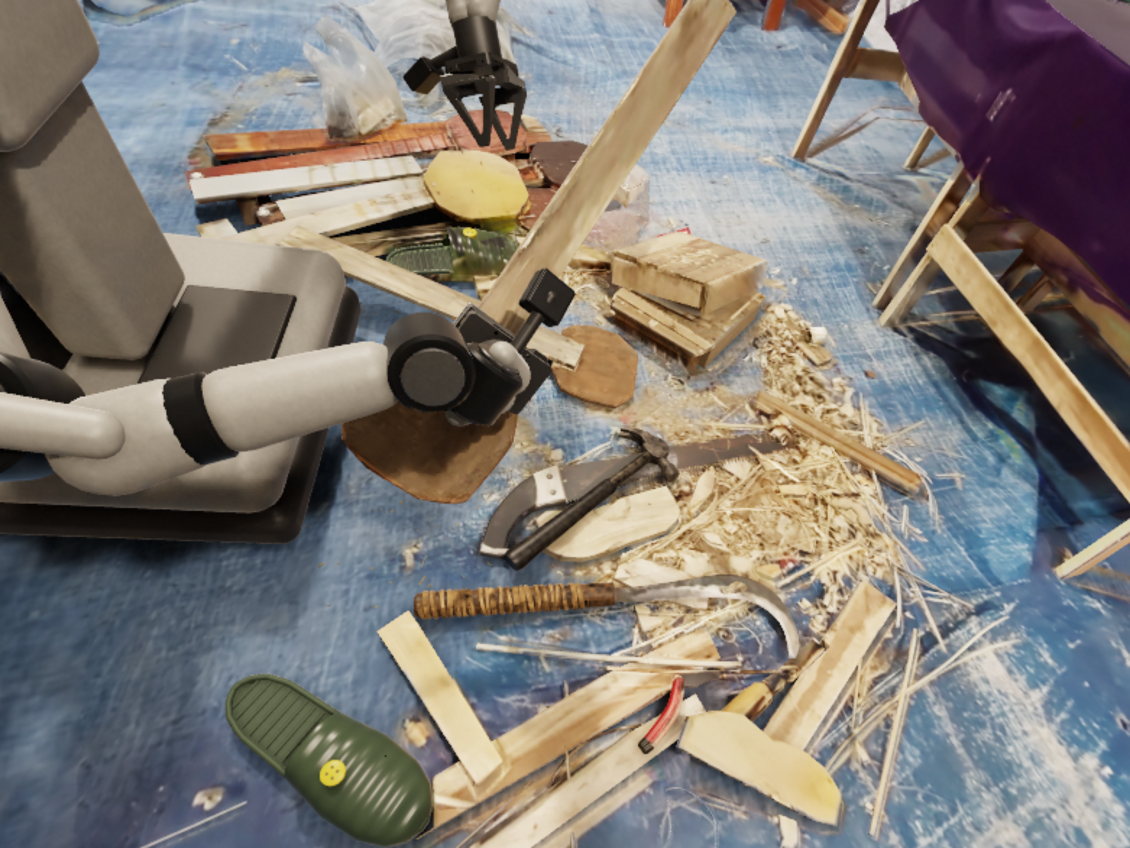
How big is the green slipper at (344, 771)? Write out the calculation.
Real size: about 30.3 cm
Edge pixels: (227, 696), (428, 824)
Apparent size = sqrt((428 - 227)^2 + (824 - 696)^2) = 238 px
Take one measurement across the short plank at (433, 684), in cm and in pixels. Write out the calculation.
Real size: about 25.2 cm
Edge pixels: (393, 621), (491, 774)
Apparent size = sqrt((491 - 393)^2 + (774 - 621)^2) = 182 px
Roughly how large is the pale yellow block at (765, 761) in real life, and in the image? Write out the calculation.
Real size: about 24.5 cm
Edge pixels: (686, 718), (840, 802)
Apparent size = sqrt((840 - 686)^2 + (802 - 718)^2) = 175 px
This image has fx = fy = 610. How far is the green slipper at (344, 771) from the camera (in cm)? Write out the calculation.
Depth = focal length * real size / apparent size = 610 * 30.3 / 238 = 77.7 cm
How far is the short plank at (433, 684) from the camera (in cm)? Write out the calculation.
Depth = focal length * real size / apparent size = 610 * 25.2 / 182 = 84.5 cm
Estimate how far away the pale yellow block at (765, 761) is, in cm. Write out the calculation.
Depth = focal length * real size / apparent size = 610 * 24.5 / 175 = 85.4 cm
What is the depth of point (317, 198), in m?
1.225
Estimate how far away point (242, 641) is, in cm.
83.1
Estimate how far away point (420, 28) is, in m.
1.541
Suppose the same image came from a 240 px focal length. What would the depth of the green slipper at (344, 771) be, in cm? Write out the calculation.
Depth = focal length * real size / apparent size = 240 * 30.3 / 238 = 30.6 cm
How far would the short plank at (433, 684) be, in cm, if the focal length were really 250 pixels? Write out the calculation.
Depth = focal length * real size / apparent size = 250 * 25.2 / 182 = 34.6 cm
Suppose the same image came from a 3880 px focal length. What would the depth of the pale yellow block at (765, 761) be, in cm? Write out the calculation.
Depth = focal length * real size / apparent size = 3880 * 24.5 / 175 = 543.2 cm
